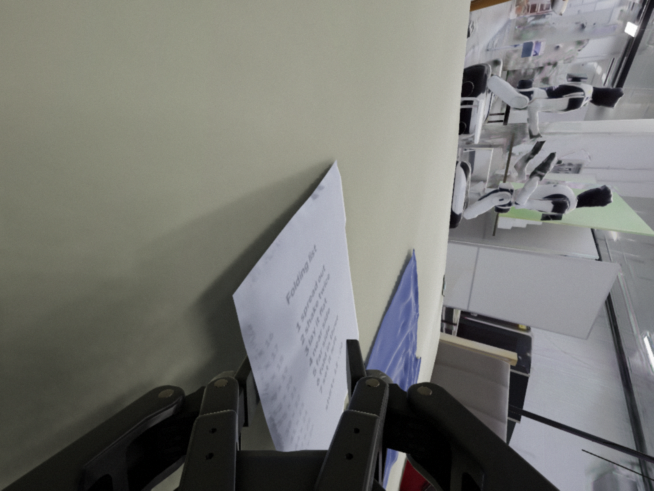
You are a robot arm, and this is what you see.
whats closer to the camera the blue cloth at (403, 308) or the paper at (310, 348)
The paper.
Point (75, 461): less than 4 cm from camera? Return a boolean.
False
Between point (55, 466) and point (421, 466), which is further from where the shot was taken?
Point (421, 466).
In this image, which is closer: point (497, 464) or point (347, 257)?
Point (497, 464).
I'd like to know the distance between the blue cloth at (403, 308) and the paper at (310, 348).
About 42.4 cm.
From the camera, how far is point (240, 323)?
About 11.6 cm.
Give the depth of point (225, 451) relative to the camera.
About 7.5 cm.
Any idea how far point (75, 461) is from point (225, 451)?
About 4.1 cm.
